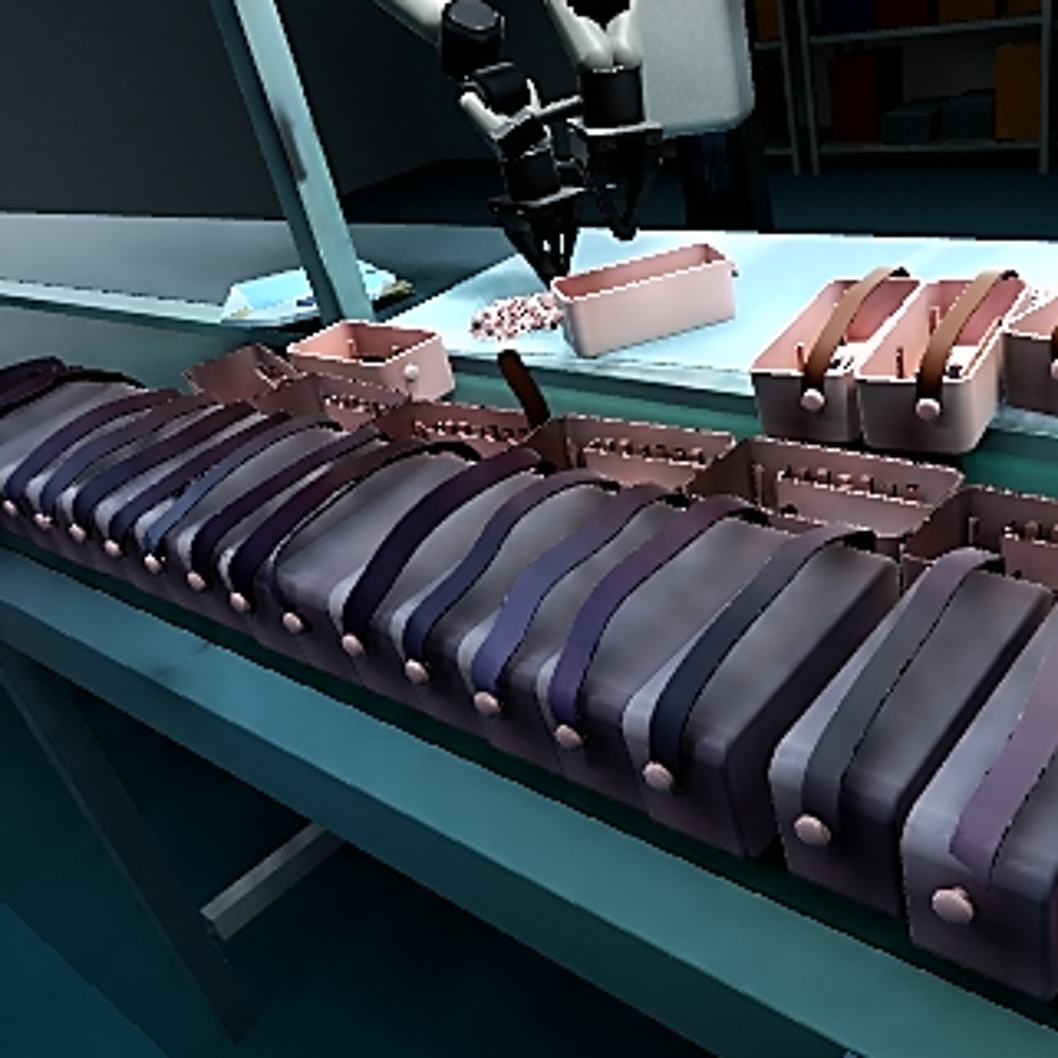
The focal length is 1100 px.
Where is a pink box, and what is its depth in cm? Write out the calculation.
Pixel: (627, 318)
Opposite edges: (557, 322), (737, 275)
Apparent size = sqrt((737 - 557)**2 + (322 - 275)**2) = 186 px
True size ~ 18.2 cm
Depth = focal length * true size / apparent size = 1100 * 18.2 / 186 = 107.6 cm
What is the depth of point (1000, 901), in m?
0.419
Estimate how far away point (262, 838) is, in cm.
170.5
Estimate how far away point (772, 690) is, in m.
0.515
